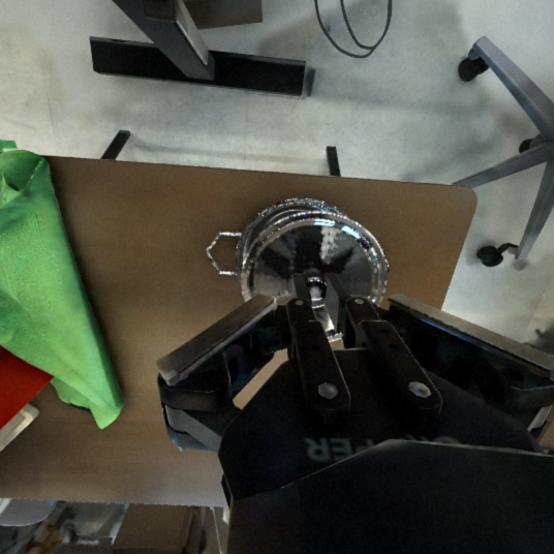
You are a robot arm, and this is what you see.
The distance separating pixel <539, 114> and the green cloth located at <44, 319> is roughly 110.2 centimeters.
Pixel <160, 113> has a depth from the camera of 78.2 centimeters.
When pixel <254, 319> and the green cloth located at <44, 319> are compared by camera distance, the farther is the green cloth located at <44, 319>.
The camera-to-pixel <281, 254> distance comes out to 17.1 centimeters.
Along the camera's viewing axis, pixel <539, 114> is 67.5 centimeters out.
